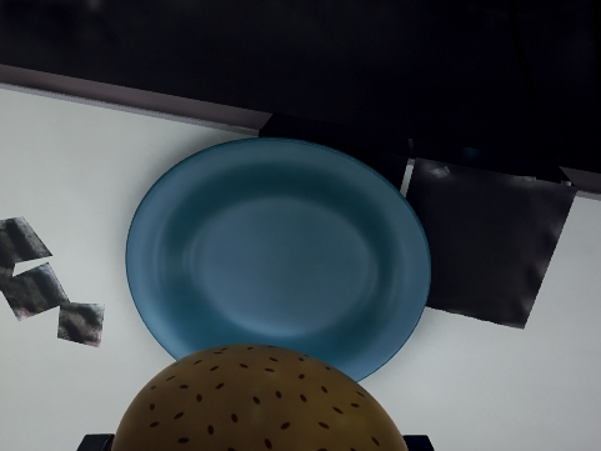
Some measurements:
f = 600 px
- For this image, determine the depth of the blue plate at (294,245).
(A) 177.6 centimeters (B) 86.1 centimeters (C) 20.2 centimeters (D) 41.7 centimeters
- (C)
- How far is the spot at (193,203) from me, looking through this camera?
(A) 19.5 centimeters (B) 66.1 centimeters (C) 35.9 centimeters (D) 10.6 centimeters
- (A)
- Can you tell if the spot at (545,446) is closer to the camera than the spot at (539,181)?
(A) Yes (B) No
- (B)
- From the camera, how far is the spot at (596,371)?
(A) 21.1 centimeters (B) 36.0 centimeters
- (A)
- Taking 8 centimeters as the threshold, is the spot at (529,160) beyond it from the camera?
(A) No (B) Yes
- (B)
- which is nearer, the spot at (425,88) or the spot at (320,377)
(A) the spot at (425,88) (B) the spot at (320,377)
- (B)
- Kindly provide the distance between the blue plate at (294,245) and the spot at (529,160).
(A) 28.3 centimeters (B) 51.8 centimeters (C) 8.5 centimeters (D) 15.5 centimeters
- (C)
